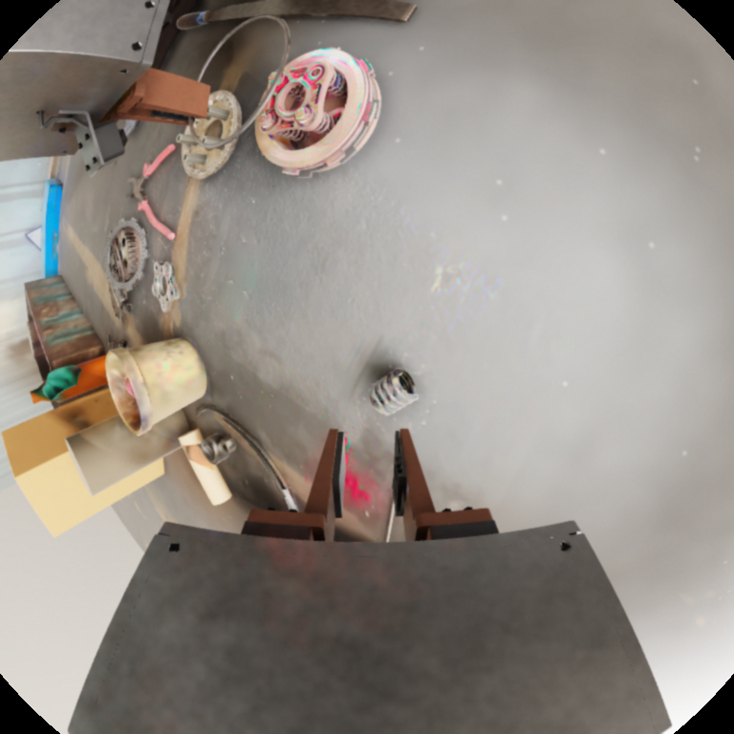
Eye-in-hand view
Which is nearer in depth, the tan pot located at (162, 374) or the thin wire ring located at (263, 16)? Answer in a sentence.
Out of the tan pot located at (162, 374) and the thin wire ring located at (263, 16), closest to the camera is the thin wire ring.
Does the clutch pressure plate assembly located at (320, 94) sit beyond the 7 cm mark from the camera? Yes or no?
yes
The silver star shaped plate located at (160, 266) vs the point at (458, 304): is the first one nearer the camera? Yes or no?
no
